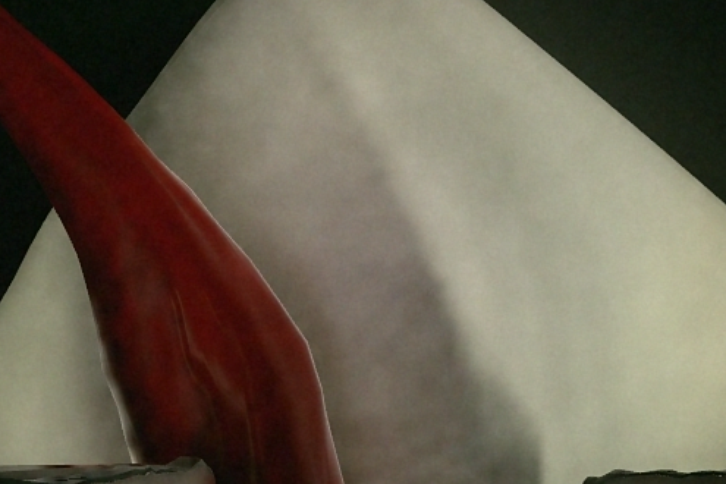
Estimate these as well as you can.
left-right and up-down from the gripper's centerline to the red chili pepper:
left by 2.0 cm; up by 0.5 cm
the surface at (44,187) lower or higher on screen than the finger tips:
higher
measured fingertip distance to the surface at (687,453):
4.5 cm
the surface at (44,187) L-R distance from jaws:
left by 4.0 cm
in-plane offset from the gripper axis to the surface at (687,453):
right by 4.0 cm; down by 1.3 cm
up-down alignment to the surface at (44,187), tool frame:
up by 2.0 cm
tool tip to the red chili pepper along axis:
0.9 cm
